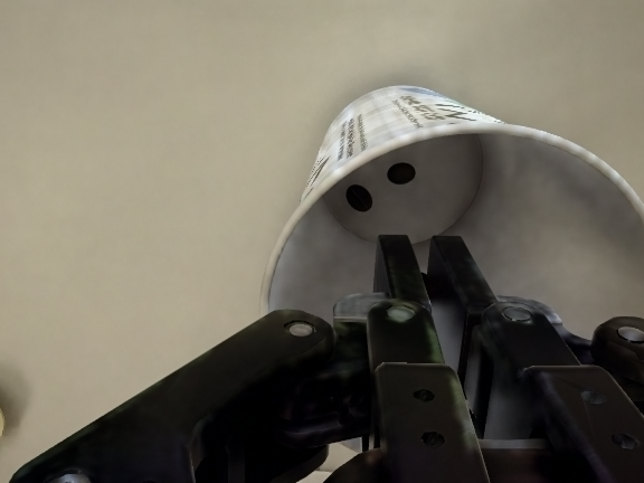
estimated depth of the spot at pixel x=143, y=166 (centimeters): 25.5
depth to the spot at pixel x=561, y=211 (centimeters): 19.4
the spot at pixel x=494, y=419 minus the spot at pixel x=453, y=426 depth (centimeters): 3.0
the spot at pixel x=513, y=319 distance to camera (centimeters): 12.4
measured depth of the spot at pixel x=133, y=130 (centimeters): 24.9
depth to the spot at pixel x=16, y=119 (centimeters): 24.6
